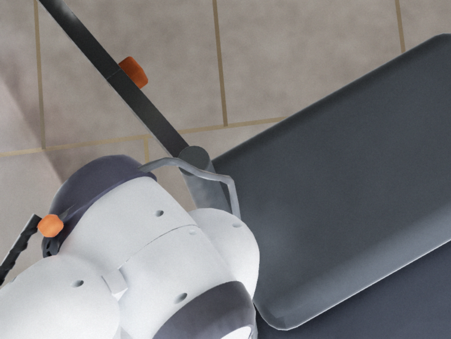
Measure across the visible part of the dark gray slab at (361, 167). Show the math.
True size ≈ 22.1 cm
Opposite edges: (322, 97), (414, 260)
Size in the image = √((414 - 322)² + (260 - 97)²) = 187 px
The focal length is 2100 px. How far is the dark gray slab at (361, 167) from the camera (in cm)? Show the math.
Distance from the camera = focal length · true size / size in the image = 2100 · 22.1 / 187 = 248.2 cm
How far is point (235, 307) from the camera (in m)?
1.805
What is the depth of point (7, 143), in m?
3.505
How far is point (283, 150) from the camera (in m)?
2.423
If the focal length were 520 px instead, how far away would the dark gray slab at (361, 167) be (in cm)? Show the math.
Distance from the camera = focal length · true size / size in the image = 520 · 22.1 / 187 = 61.5 cm
